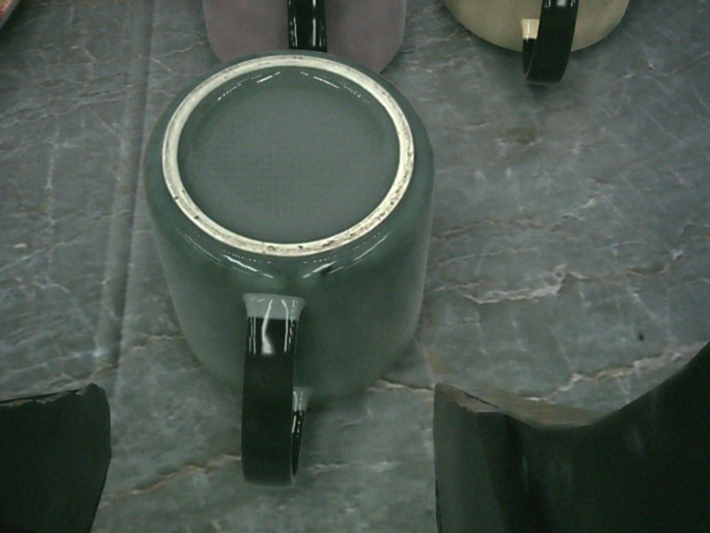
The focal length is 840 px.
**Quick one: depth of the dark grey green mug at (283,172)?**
23.6 centimetres.

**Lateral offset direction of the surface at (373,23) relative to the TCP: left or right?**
Right.

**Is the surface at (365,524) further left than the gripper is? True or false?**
False.

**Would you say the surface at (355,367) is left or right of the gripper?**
Right.

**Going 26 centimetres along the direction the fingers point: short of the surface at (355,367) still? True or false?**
False.

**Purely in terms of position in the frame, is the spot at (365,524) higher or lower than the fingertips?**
Lower.

